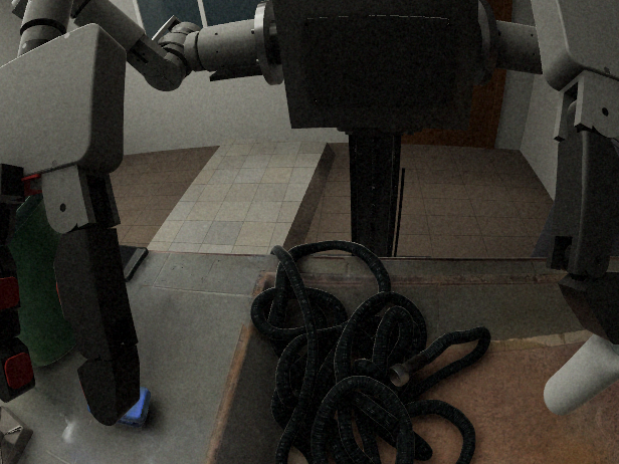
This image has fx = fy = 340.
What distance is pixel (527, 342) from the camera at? From where the picture was taken, pixel (527, 342) is about 19.6 inches away.
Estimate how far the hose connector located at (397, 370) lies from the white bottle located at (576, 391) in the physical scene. Measured point to point, the white bottle located at (576, 391) and the hose connector located at (397, 370) are 9.8 inches apart.
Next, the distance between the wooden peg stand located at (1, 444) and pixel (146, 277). The distance from the wooden peg stand located at (1, 444) to pixel (146, 277) is 16.6 inches.
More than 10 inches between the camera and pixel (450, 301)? Yes
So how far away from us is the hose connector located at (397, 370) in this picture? The distance between the lens and the hose connector located at (397, 370) is 16.5 inches.
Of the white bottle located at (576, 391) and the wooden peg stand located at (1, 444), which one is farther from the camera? Measured from the camera, the farther of the wooden peg stand located at (1, 444) and the white bottle located at (576, 391) is the wooden peg stand.
